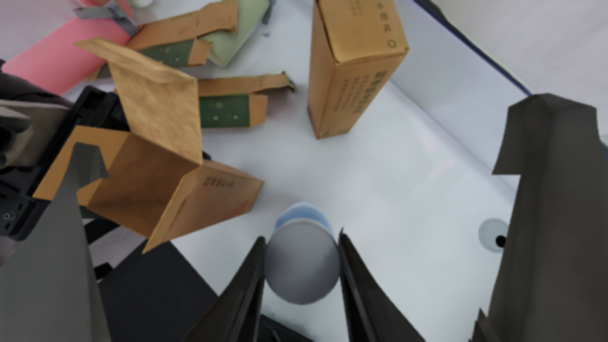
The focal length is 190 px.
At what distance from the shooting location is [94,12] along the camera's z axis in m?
0.300

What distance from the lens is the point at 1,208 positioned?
0.312 meters

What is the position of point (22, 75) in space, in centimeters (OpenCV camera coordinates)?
(-44.3, -15.0, 29.4)

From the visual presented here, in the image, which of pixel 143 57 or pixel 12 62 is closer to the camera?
pixel 143 57

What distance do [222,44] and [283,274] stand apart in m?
0.370

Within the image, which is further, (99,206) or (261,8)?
(261,8)

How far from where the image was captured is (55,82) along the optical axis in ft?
1.035

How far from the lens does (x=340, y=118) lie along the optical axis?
0.854 feet

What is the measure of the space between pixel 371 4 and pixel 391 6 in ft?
0.054

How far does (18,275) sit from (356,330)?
11.2 centimetres

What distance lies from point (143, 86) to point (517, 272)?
154 millimetres

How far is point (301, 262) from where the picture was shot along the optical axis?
0.335 ft

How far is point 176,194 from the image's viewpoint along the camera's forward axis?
0.108 meters

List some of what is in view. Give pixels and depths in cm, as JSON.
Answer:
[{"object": "standing brown box", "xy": [345, 29], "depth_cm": 14.7}, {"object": "water bottle", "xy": [311, 239], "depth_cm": 10.4}, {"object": "brown cardboard box", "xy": [172, 172], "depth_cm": 19.2}]

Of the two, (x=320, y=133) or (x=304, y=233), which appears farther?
(x=320, y=133)

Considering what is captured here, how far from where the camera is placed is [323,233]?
10.4 cm

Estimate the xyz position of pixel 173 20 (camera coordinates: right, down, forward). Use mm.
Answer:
(-226, -260, 323)

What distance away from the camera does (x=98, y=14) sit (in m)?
0.303
